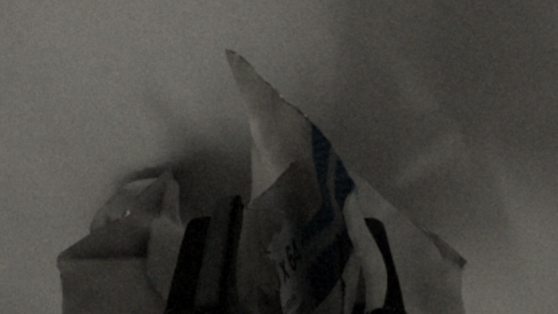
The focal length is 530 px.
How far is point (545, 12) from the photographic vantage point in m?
0.249

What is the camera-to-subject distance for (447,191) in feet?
1.028

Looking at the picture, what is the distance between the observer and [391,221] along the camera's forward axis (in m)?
0.213

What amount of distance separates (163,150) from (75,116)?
4.9 centimetres

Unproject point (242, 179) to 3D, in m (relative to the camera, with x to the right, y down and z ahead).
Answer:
(-0.021, 0.013, 0.308)

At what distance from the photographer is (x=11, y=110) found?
0.281 meters

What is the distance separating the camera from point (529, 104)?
27.8 cm

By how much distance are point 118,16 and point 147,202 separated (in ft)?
0.315

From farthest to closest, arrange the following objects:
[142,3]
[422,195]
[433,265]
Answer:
1. [422,195]
2. [142,3]
3. [433,265]

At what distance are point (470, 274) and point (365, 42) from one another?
190 mm

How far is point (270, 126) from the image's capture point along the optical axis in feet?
0.503

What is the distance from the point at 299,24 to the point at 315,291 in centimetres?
16.0

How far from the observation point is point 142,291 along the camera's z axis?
0.751 ft

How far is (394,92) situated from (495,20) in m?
0.059

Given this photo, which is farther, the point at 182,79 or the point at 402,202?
the point at 402,202

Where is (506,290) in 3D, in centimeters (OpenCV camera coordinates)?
(16.0, 9.4, 36.6)

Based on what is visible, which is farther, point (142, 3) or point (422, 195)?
point (422, 195)

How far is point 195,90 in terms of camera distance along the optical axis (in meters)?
0.274

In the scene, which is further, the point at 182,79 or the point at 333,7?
the point at 182,79

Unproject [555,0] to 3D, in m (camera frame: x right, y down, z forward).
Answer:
(0.130, -0.073, 0.246)

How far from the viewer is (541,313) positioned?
0.380 metres

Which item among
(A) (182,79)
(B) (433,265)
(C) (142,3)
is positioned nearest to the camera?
(B) (433,265)

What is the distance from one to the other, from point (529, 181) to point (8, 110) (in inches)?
11.58
